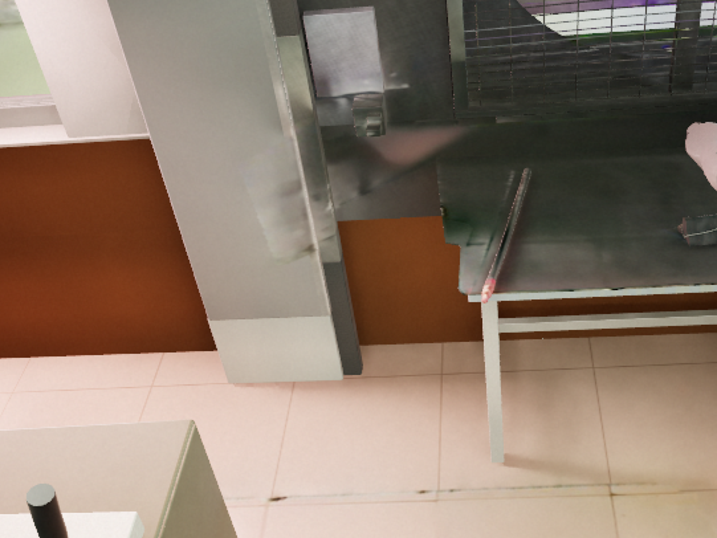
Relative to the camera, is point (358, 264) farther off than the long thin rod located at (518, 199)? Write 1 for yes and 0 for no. 1
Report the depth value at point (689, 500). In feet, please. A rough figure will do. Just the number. 8
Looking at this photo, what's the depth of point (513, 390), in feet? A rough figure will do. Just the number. 10
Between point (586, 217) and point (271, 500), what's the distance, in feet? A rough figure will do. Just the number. 4
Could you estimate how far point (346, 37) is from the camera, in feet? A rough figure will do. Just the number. 8
